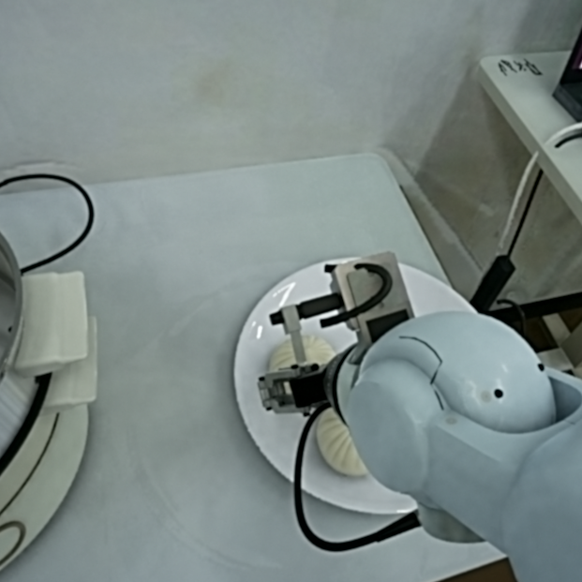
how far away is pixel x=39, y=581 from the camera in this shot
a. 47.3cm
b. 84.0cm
a. 47.3cm
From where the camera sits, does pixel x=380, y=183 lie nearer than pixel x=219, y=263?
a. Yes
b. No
b. No
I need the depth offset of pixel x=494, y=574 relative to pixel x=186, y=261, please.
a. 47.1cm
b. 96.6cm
a. 47.1cm
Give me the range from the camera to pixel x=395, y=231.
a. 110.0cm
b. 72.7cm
b. 72.7cm
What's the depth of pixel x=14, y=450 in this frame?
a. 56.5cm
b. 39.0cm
b. 39.0cm
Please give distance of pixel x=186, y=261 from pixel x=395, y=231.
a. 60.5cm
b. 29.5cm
b. 29.5cm
